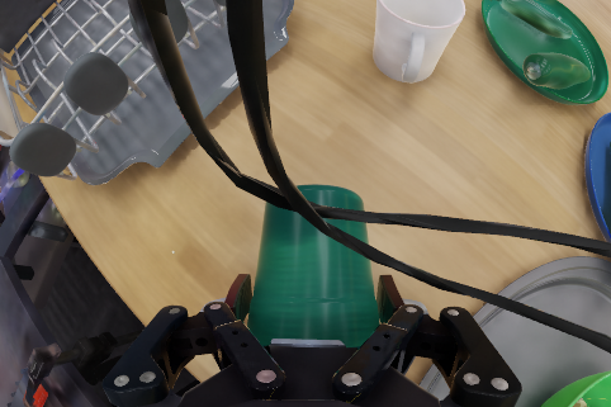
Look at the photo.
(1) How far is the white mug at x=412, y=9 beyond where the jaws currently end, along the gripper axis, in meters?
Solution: around 0.121 m
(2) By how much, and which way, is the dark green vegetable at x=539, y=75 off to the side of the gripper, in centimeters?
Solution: right by 19.9 cm
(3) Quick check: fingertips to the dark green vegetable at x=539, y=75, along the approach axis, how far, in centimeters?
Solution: around 7.7 cm
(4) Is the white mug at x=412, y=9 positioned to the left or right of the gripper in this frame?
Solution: right
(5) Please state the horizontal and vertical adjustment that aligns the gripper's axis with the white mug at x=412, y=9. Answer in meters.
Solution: right by 0.089 m, up by 0.214 m
